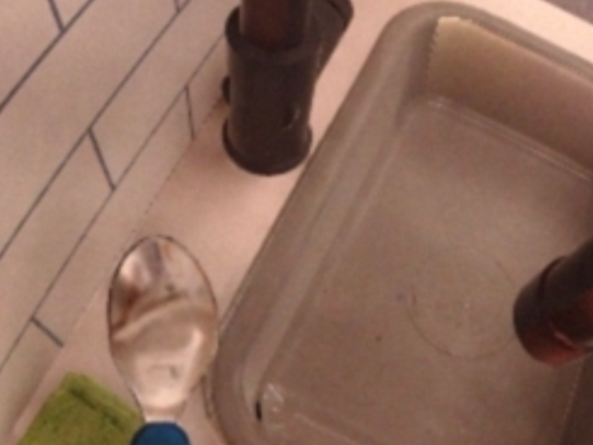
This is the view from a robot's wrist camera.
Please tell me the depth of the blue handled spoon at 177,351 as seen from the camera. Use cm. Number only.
16.0
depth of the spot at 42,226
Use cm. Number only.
15.8
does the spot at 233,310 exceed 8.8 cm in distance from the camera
yes
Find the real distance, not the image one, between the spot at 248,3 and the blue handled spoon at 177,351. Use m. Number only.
0.102
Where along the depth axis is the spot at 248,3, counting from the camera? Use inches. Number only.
6.8
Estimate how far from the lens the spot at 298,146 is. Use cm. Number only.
23.7
